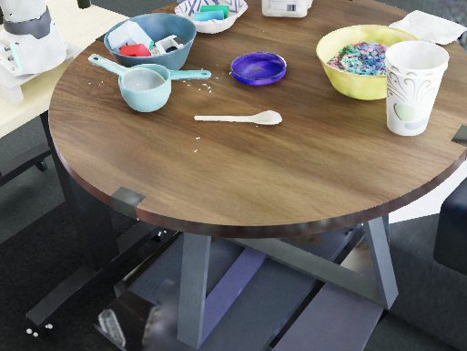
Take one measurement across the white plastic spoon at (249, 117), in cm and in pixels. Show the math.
Real span ~ 14.6 cm
Edge pixels: (194, 117), (281, 117)
Span in pixels = 281 - 194 = 87 px
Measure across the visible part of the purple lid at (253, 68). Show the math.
Real span ~ 10.2 cm
Edge pixels: (230, 68), (285, 68)
Span in pixels = 285 - 230 = 55 px
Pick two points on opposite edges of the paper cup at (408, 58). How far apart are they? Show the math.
Real span ~ 8.8 cm
Edge pixels: (385, 58), (448, 58)
Span in pixels = 448 - 385 = 63 px
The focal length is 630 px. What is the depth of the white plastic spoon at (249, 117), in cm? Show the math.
Depth = focal length * real span / span in pixels = 630 * 14.6 / 87 = 105.7 cm
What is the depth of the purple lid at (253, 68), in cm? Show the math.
Depth = focal length * real span / span in pixels = 630 * 10.2 / 55 = 116.8 cm
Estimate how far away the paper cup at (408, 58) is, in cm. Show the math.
Depth = focal length * real span / span in pixels = 630 * 8.8 / 63 = 88.0 cm
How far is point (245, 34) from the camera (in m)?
1.289
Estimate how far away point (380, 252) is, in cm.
120.7
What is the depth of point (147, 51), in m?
1.150
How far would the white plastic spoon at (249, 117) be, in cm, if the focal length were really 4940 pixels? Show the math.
Depth = focal length * real span / span in pixels = 4940 * 14.6 / 87 = 829.0 cm
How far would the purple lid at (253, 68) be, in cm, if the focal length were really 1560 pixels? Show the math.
Depth = focal length * real span / span in pixels = 1560 * 10.2 / 55 = 289.3 cm
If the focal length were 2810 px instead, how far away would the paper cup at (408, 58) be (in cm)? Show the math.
Depth = focal length * real span / span in pixels = 2810 * 8.8 / 63 = 392.5 cm
